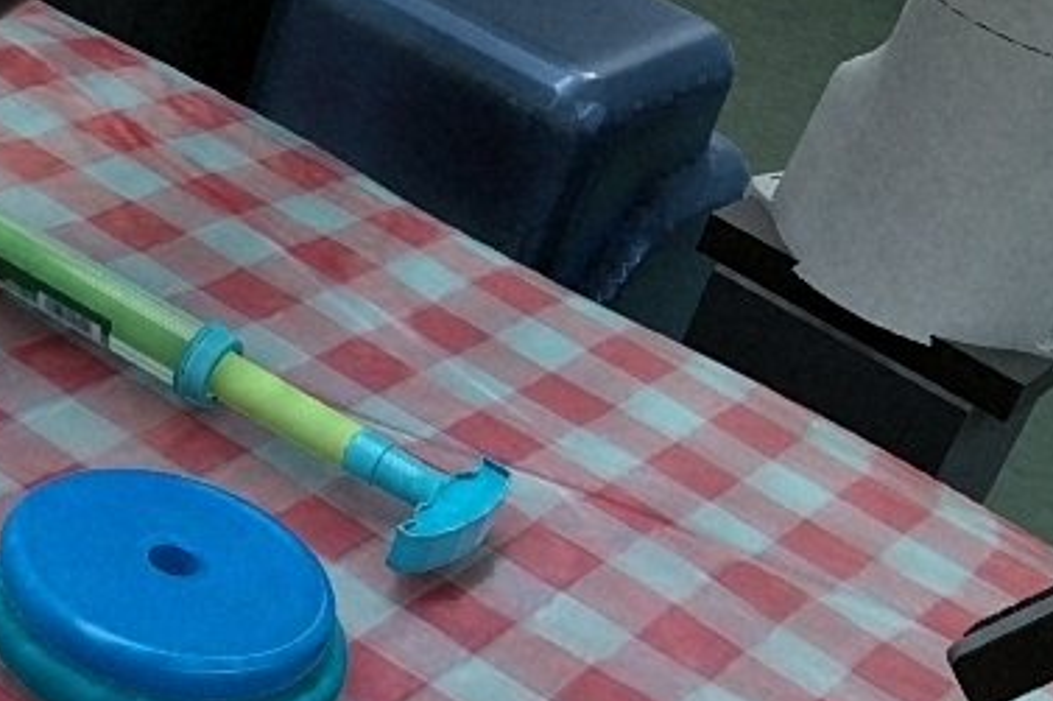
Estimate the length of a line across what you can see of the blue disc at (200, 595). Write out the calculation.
Real span: about 10.7 cm
Opposite edges: (0, 529), (330, 639)
Apparent span = sqrt((330 - 0)^2 + (639 - 529)^2) = 348 px
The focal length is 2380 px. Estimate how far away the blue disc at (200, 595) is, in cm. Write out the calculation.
Depth = focal length * real span / apparent span = 2380 * 10.7 / 348 = 73.2 cm
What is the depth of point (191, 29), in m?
1.35
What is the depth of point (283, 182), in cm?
107.5
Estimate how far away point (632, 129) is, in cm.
125.0
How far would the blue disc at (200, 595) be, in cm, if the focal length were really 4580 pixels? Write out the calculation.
Depth = focal length * real span / apparent span = 4580 * 10.7 / 348 = 140.8 cm
